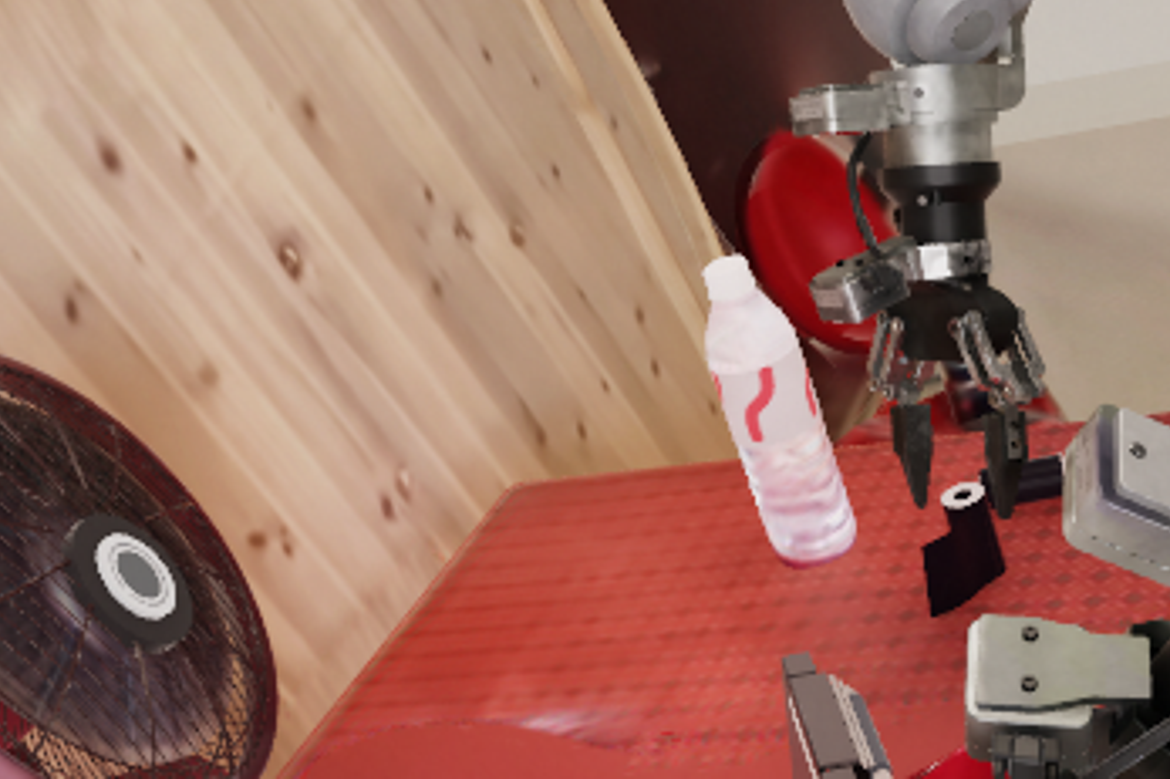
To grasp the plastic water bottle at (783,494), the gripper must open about 0.062 m.
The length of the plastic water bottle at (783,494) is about 0.196 m.
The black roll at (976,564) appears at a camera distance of 1.145 m.
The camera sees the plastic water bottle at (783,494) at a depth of 1.210 m.
